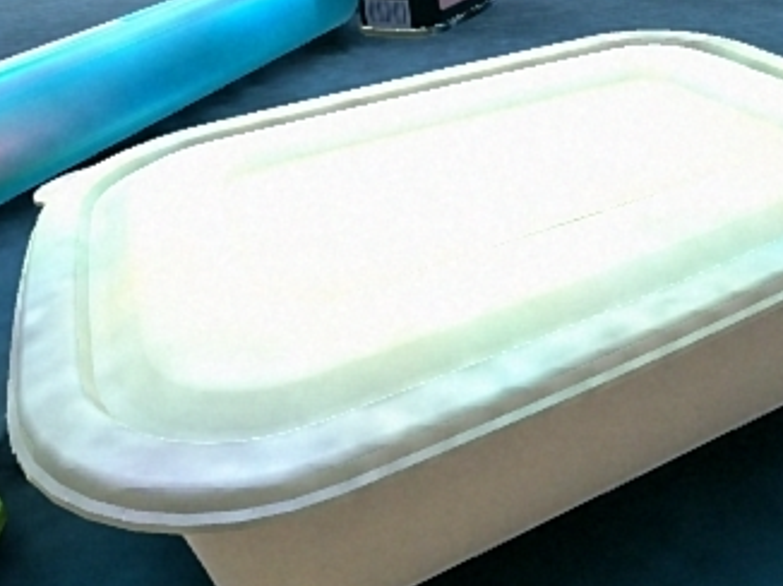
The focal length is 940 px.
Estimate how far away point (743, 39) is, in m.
0.465
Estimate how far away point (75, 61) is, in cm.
34.3
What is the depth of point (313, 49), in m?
0.498
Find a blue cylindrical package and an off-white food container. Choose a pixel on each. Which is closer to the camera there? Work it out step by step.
Blue cylindrical package: pixel (68, 111), depth ≈ 33.0 cm
Off-white food container: pixel (411, 327), depth ≈ 14.0 cm
Depths: 14.0 < 33.0
Closer: off-white food container
